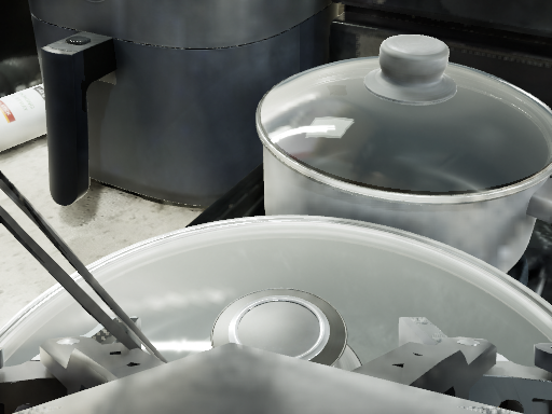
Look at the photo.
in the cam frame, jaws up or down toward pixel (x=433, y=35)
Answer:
Up
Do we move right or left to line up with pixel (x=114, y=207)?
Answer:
Left
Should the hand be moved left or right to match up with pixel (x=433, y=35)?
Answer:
Right
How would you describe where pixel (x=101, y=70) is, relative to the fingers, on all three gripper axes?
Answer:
13.9 cm left / 14.5 cm up / 31.5 cm forward
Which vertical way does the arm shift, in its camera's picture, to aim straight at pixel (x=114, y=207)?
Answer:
Up
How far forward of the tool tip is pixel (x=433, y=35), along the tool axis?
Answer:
~35.1 cm
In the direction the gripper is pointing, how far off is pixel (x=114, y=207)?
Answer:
~39.4 cm
